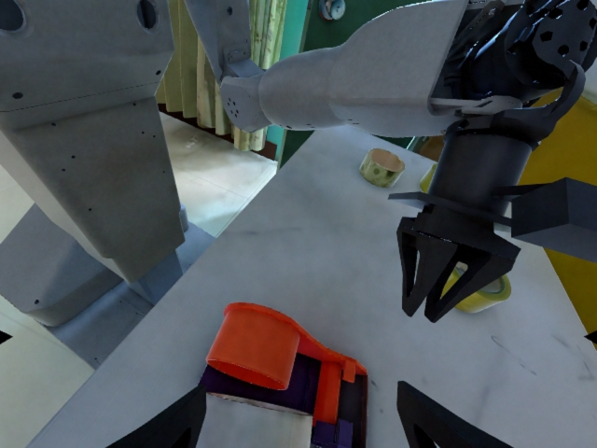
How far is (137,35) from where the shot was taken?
0.243 meters

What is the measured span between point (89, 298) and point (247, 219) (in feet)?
2.091

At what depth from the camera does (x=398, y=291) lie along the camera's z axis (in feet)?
1.093

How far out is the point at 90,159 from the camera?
31.8 cm

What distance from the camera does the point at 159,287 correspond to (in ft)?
2.163

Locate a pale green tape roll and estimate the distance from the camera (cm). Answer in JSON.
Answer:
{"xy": [389, 164], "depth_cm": 54.0}

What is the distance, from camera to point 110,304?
0.673 meters

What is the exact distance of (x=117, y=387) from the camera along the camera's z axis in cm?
19.8

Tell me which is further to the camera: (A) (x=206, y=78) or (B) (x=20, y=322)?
(A) (x=206, y=78)

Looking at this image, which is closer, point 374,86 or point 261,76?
point 374,86

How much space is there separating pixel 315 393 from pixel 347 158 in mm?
485

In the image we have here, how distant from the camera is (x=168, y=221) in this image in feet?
1.725

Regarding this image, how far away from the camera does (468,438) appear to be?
0.062m

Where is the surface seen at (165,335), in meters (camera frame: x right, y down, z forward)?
(-0.138, 0.116, 0.231)

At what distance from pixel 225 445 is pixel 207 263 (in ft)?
0.638

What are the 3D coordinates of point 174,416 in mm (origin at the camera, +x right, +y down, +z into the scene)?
(-43, 67, 78)

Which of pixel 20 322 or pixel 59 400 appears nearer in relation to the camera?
pixel 59 400

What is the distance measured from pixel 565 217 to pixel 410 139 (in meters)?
1.464
